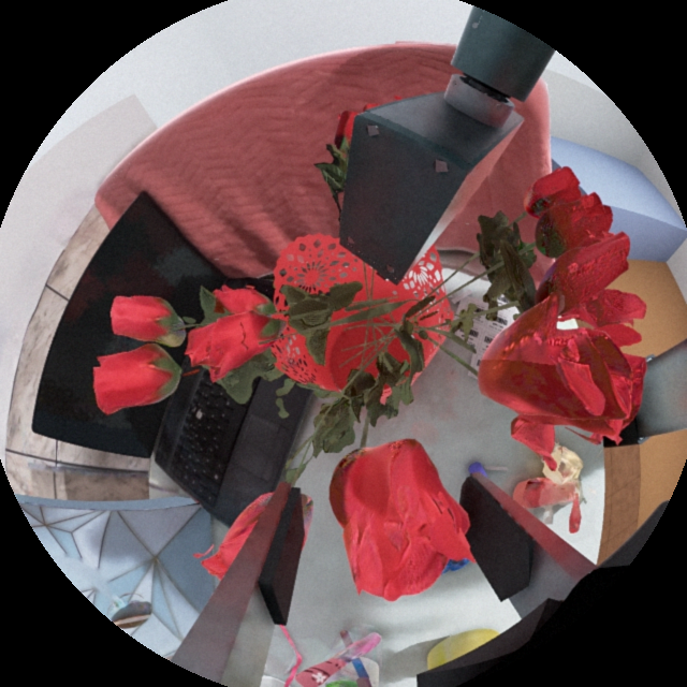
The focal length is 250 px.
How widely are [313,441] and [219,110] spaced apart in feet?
1.075

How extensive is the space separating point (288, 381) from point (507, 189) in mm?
320

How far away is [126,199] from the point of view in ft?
0.727

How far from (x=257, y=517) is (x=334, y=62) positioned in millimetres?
335

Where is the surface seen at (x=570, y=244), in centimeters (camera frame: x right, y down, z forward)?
(12.4, -5.4, 8.8)

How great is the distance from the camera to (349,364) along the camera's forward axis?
1.121 feet

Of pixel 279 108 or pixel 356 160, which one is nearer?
pixel 356 160

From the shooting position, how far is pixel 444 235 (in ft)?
1.139

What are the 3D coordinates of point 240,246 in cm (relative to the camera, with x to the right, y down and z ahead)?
(-16.3, -15.4, 35.3)

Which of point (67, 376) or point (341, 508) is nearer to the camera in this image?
point (341, 508)

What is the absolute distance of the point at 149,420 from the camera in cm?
32.0

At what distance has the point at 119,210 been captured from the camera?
235 millimetres

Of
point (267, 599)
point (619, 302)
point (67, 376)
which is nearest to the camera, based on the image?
point (267, 599)

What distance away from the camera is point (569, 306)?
0.081m

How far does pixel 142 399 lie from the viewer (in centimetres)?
9.6

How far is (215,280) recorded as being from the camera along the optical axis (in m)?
0.407

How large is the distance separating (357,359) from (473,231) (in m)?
0.268
